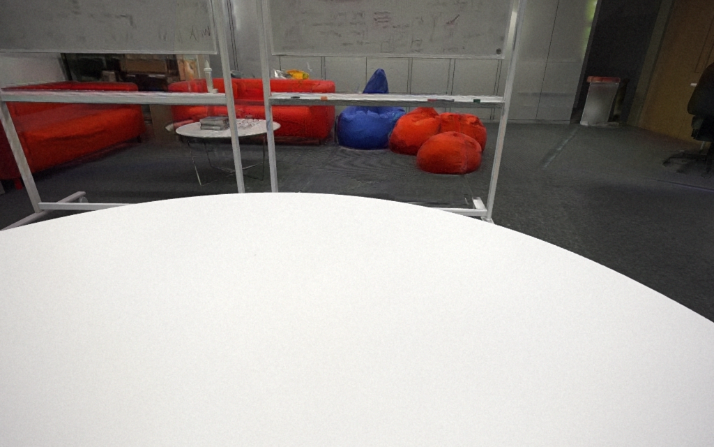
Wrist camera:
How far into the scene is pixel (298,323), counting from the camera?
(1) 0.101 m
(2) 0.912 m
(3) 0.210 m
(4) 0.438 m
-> 4
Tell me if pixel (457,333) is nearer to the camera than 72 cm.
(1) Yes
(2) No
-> 1
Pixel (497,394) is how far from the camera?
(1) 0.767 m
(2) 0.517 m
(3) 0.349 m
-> 3
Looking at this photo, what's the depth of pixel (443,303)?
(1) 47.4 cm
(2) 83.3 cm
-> 1
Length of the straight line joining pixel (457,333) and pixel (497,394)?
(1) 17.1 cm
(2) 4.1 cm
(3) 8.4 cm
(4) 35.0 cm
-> 3
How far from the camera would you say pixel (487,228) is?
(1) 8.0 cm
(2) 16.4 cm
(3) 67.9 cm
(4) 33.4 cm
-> 3
